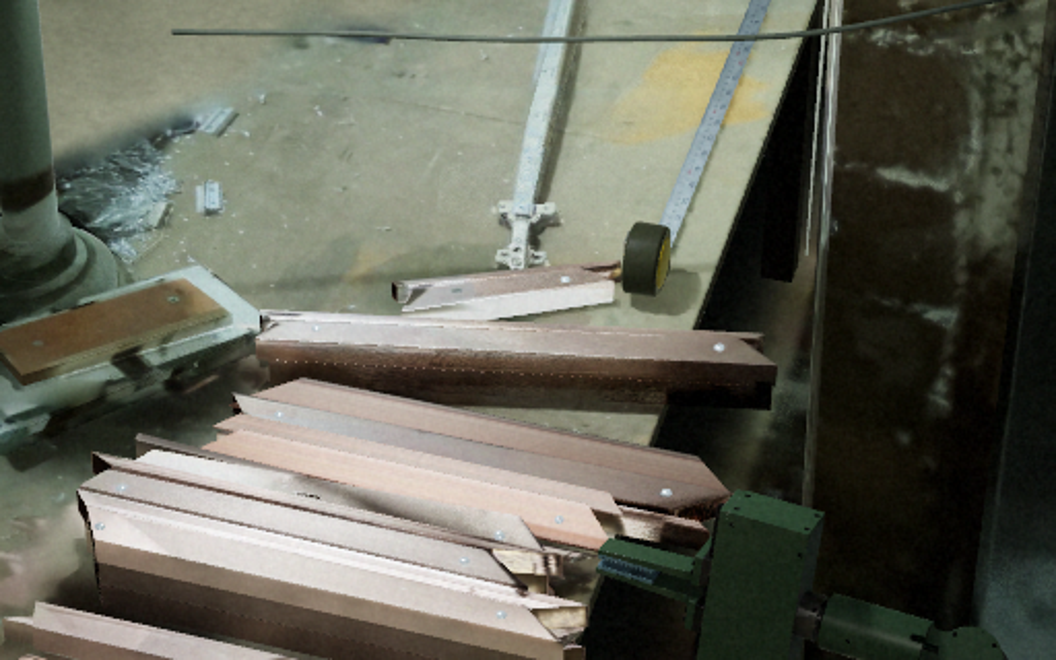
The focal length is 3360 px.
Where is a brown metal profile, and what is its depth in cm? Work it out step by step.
Location: (537, 438)
Opposite edges: (276, 386), (713, 474)
Apparent size = √((713 − 276)² + (474 − 386)²) = 446 px
Real size ≈ 37.3 cm
Distance = focal length × real size ÷ apparent size = 3360 × 37.3 ÷ 446 = 281.0 cm
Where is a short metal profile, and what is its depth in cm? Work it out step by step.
Location: (432, 298)
Opposite edges: (404, 303), (614, 283)
Apparent size = √((614 − 404)² + (303 − 283)²) = 211 px
Real size ≈ 18.3 cm
Distance = focal length × real size ÷ apparent size = 3360 × 18.3 ÷ 211 = 291.4 cm
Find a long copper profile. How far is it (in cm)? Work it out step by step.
Location: (458, 343)
Opposite edges: (255, 345), (777, 372)
Apparent size = √((777 − 255)² + (372 − 345)²) = 523 px
Real size ≈ 43.4 cm
Distance = focal length × real size ÷ apparent size = 3360 × 43.4 ÷ 523 = 278.8 cm
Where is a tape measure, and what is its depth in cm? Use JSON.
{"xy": [638, 267], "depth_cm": 288.0}
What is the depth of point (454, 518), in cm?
260.9
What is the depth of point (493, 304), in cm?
288.2
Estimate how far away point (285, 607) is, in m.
2.549
